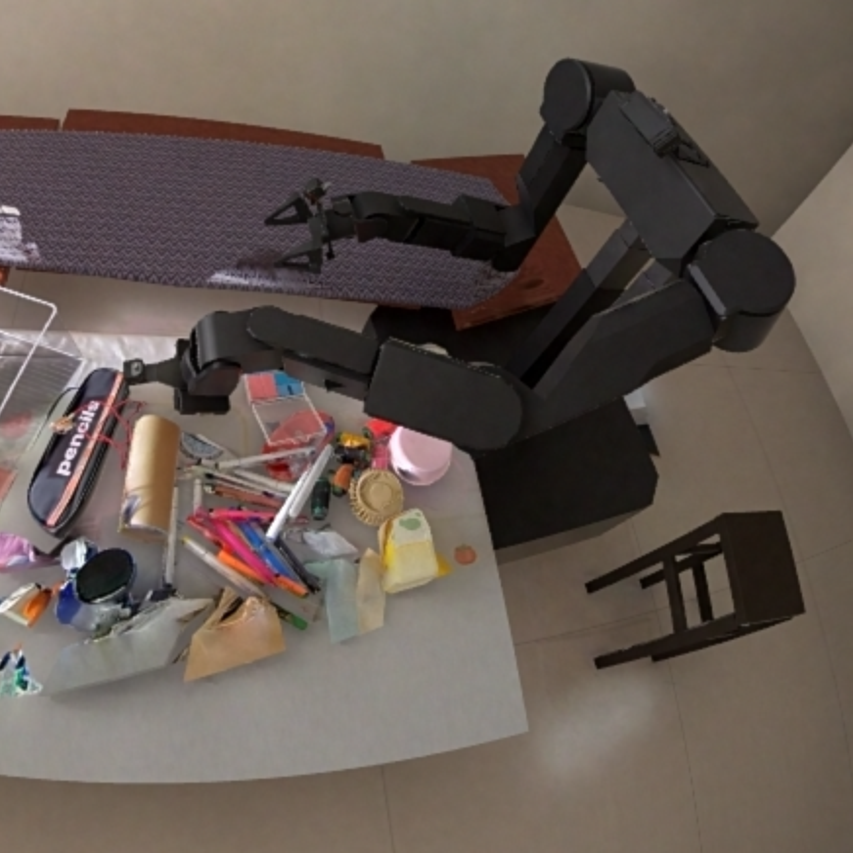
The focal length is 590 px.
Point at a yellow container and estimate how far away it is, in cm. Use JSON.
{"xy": [409, 548], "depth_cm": 74.8}
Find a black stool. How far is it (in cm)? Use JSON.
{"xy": [777, 599], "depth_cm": 85.1}
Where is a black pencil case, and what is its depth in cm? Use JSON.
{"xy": [83, 462], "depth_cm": 69.7}
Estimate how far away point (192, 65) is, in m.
1.55
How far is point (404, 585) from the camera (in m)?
0.73
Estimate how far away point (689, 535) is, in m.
1.00
